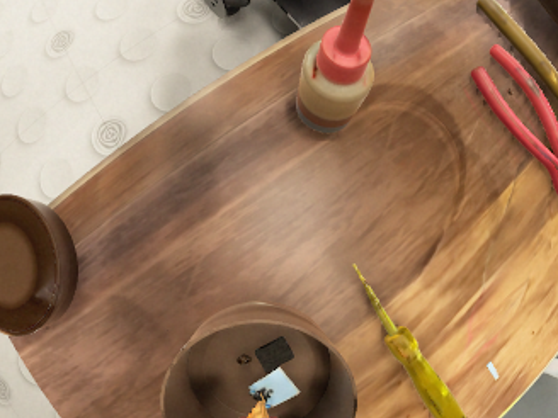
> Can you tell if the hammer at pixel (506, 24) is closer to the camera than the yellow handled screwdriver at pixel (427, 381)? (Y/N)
N
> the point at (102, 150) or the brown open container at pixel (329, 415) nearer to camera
the brown open container at pixel (329, 415)
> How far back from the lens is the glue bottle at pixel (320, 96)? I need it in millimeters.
169 millimeters
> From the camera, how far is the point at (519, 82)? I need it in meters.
0.232 meters
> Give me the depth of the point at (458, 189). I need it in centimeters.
22.9 centimeters
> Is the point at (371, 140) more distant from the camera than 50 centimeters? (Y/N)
N
